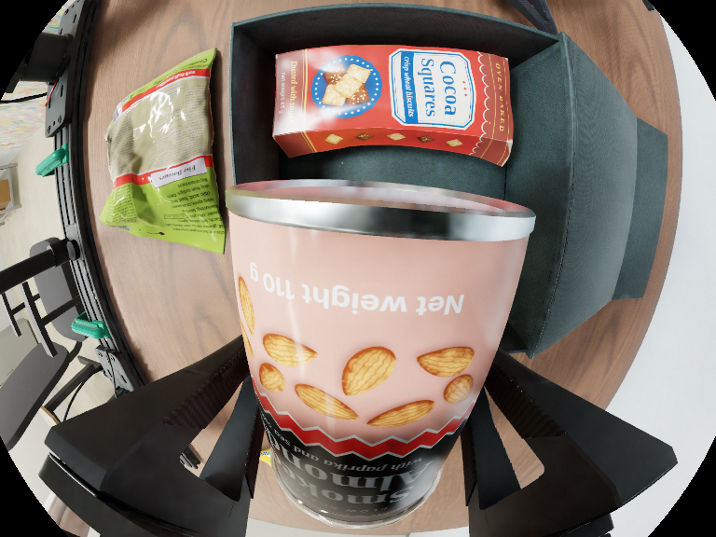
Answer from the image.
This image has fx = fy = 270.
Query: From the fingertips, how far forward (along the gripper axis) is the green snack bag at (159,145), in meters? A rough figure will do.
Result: Around 0.12 m.
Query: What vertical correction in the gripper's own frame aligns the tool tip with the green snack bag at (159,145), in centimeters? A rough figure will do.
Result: Up 7 cm.
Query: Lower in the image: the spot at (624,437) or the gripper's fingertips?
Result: The spot at (624,437).
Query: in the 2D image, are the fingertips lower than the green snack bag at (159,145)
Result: Yes.
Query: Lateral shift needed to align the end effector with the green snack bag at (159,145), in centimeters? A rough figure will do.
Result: Left 17 cm.
